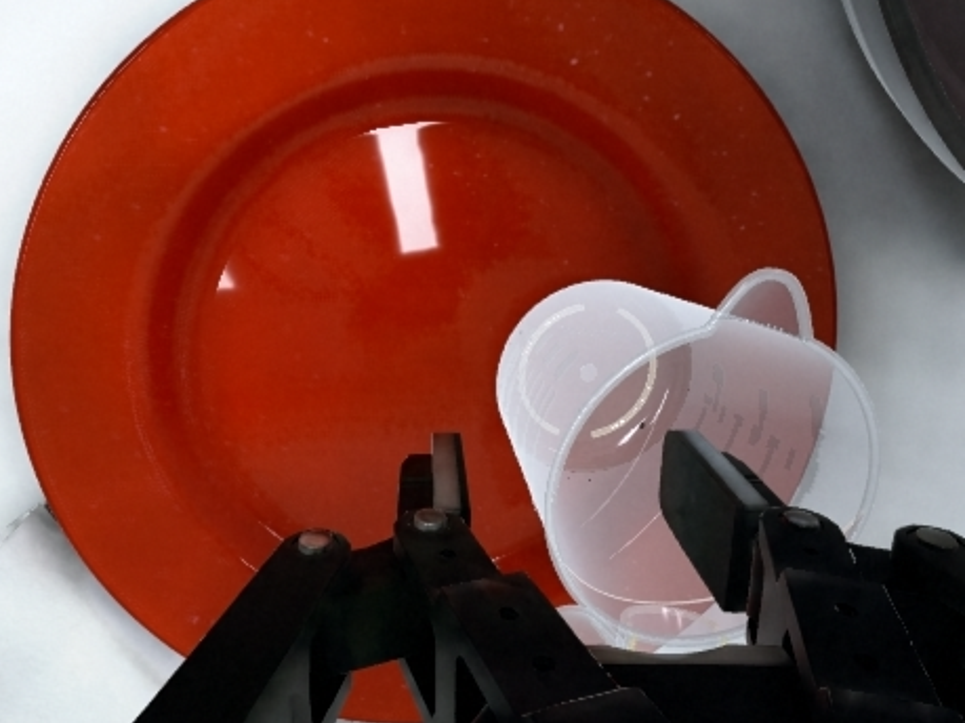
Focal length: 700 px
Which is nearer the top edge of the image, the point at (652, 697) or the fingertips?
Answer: The fingertips are closer to the top edge than the point at (652, 697).
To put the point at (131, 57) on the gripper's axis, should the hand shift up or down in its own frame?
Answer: Move the gripper up.
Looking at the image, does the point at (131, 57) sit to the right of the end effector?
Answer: No.
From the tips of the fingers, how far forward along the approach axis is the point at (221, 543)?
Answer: 6.2 cm forward.
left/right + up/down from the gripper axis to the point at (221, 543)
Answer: Shift 10.0 cm to the left and 5.8 cm down.
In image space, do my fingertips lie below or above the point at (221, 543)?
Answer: In the picture, the fingertips are above the point at (221, 543).
